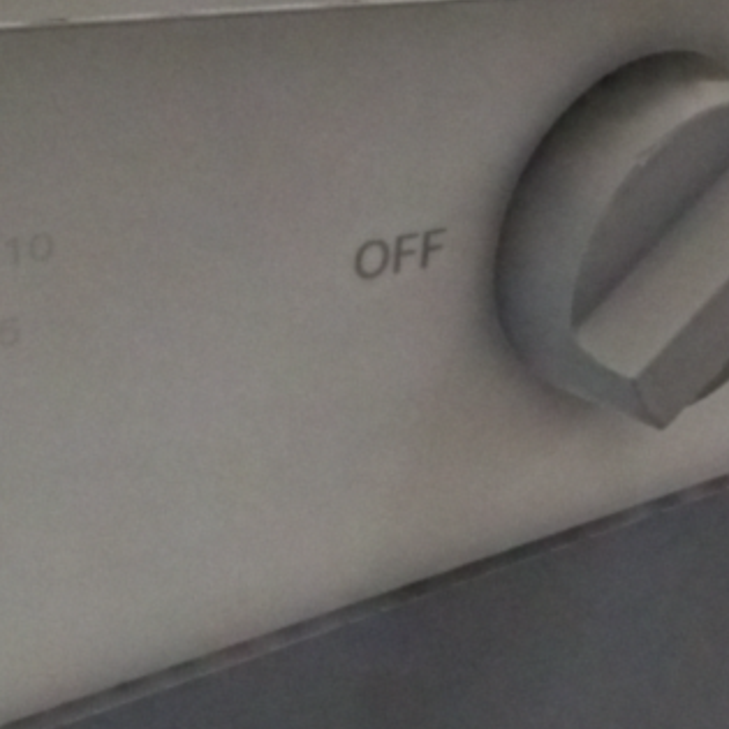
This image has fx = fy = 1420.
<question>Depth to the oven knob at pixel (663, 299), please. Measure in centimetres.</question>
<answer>16.2 cm</answer>
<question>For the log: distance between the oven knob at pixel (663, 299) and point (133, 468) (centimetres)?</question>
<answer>6.3 cm</answer>
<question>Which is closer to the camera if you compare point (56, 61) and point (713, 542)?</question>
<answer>point (56, 61)</answer>
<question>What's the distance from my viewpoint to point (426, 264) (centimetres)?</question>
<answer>16.3 cm</answer>
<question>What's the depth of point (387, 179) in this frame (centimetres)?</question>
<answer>15.4 cm</answer>
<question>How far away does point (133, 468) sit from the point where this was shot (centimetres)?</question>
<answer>15.3 cm</answer>
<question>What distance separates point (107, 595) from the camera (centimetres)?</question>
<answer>15.9 cm</answer>
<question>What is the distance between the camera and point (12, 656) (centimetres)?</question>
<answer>15.6 cm</answer>
